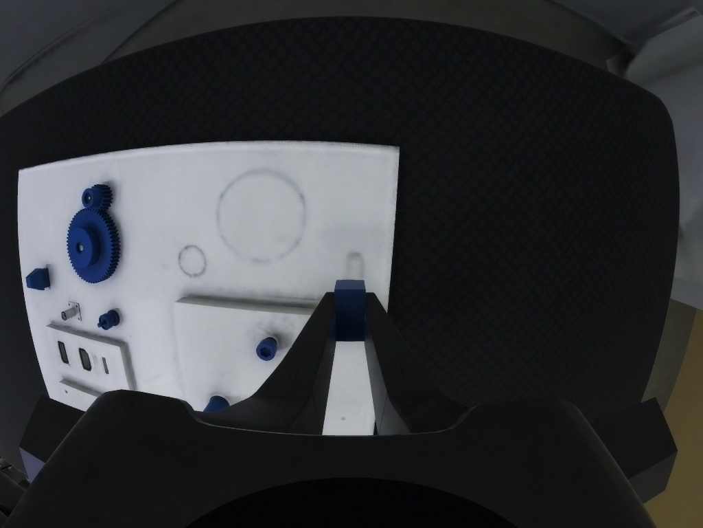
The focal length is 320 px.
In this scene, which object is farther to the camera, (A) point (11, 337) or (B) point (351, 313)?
(A) point (11, 337)

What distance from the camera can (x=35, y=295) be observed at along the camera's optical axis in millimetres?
214

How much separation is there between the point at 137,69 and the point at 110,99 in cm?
3.5

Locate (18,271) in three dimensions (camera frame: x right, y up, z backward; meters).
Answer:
(-0.378, -0.008, -0.216)

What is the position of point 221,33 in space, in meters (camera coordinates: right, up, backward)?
(-0.100, 0.177, -0.185)

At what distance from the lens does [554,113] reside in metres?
0.195

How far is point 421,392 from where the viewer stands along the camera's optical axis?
8.2 centimetres

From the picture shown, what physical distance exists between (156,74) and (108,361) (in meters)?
0.247

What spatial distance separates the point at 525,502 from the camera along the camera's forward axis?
0.011m

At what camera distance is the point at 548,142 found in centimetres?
20.0

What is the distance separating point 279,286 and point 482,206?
15.3 centimetres

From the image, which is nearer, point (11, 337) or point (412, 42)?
point (412, 42)

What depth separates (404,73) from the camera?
0.193 m

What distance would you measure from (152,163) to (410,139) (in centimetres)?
18.8

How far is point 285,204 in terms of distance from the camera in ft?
0.663

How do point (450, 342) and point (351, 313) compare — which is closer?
point (351, 313)

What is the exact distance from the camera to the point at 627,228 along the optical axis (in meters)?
0.211
